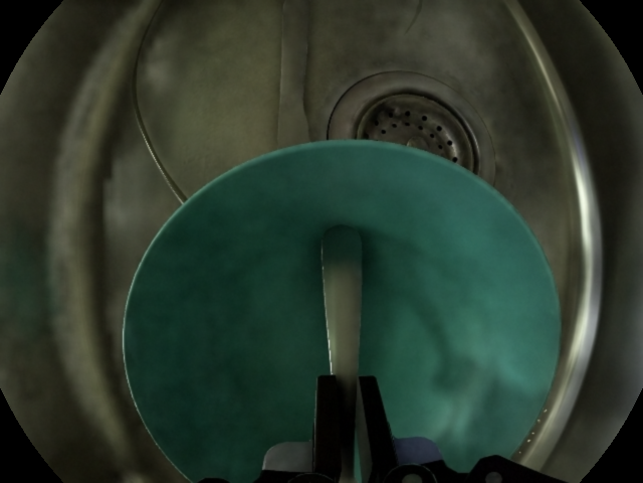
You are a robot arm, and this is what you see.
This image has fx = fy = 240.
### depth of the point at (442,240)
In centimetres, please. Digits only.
9.6

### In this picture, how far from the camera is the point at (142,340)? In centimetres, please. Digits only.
7.1

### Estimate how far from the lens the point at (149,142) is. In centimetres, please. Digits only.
13.3

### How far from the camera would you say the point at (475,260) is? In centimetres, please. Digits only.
8.9

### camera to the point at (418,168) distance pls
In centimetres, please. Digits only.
6.7

